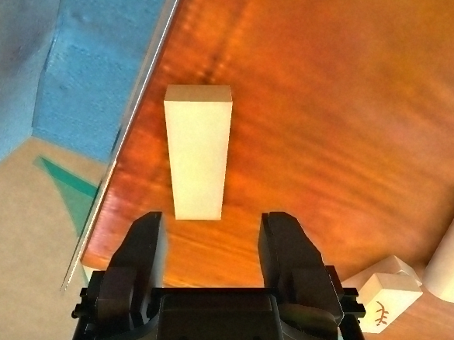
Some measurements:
(1) Hey, is the hand aimed at pixel (164, 141) to within about 2 centimetres? Answer yes or no.
Solution: no
(2) If the jaws kept going straight ahead, would they pass within 2 centimetres of the long wooden wedge block near (197, 180)? Answer yes or no.
Solution: yes
(3) Exercise: find the lateral displacement from the fingertips to pixel (298, 22). A rough figure will do.
Solution: right: 4 centimetres
(4) how far is the long wooden wedge block near (197, 180) in front of gripper along the direction its pointing
A rough figure will do.
Solution: roughly 4 centimetres
(5) depth of pixel (164, 141)
A rough figure will do.
Solution: roughly 17 centimetres
(6) fingertips to pixel (298, 22), forward component along the approach axis only? A rough figure will do.
Solution: roughly 4 centimetres
